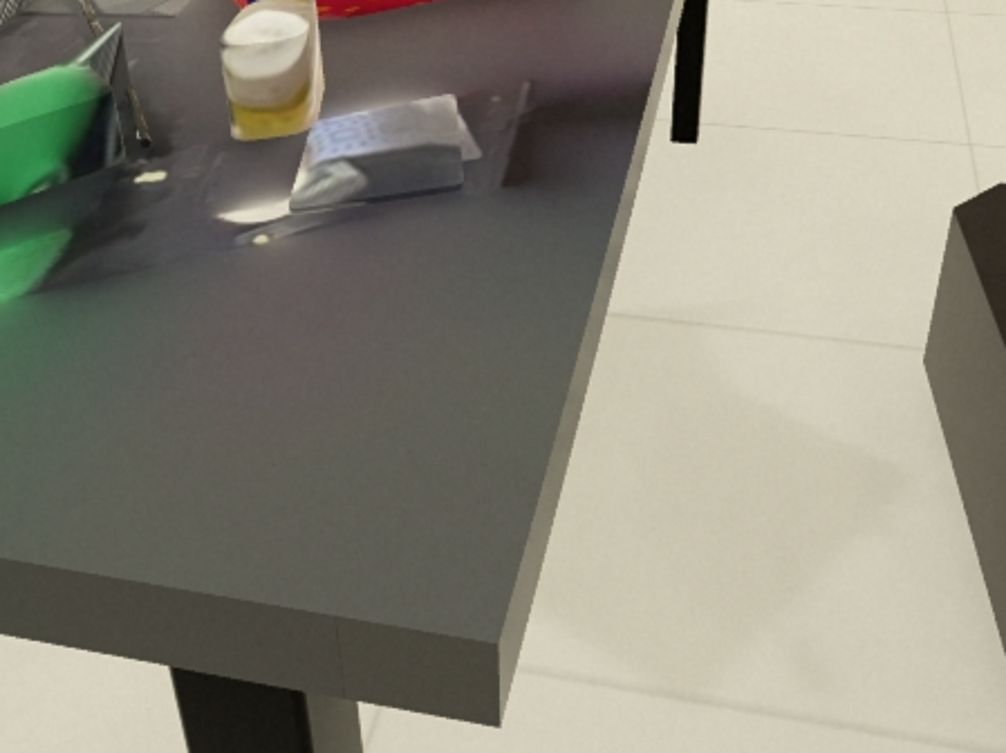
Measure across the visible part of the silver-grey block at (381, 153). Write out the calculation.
Actual size ≈ 6.4 cm
Endpoints: (300, 166), (459, 141)
Size in the image = √((459 − 300)² + (166 − 141)²) = 161 px
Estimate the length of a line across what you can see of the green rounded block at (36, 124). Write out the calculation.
Actual size ≈ 4.5 cm
Endpoints: (20, 78), (57, 185)
Size in the image = √((57 − 20)² + (185 − 78)²) = 113 px
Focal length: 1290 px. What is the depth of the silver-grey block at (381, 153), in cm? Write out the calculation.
Distance = focal length × actual size / size in the image = 1290 × 6.4 / 161 = 51.3 cm
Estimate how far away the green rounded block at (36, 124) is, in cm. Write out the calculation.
Distance = focal length × actual size / size in the image = 1290 × 4.5 / 113 = 51.4 cm
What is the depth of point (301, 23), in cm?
52.1
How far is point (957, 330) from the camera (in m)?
1.36
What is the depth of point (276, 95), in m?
0.52
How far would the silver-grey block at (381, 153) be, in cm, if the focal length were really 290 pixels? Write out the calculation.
Distance = focal length × actual size / size in the image = 290 × 6.4 / 161 = 11.5 cm
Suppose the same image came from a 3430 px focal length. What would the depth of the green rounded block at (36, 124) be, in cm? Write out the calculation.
Distance = focal length × actual size / size in the image = 3430 × 4.5 / 113 = 136.6 cm
